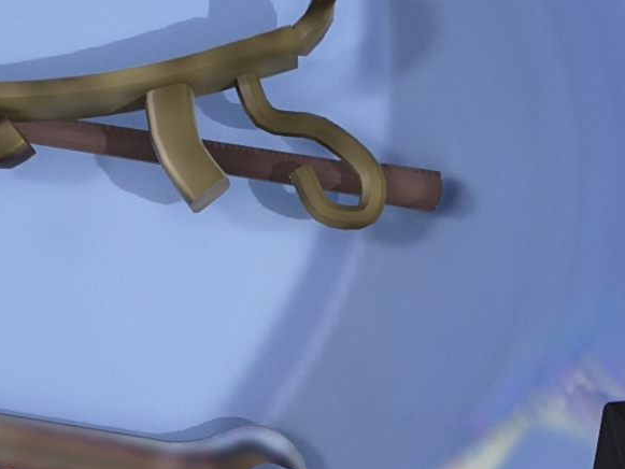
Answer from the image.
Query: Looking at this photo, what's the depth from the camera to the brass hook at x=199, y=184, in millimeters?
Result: 228 mm
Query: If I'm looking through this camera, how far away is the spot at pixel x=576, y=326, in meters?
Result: 0.242 m
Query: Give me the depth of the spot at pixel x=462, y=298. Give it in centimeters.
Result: 25.0 cm
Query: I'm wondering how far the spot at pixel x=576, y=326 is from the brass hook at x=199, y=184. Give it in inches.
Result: 3.6 in
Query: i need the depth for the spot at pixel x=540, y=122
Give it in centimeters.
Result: 25.4 cm
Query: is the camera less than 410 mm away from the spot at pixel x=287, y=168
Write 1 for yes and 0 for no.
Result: 1
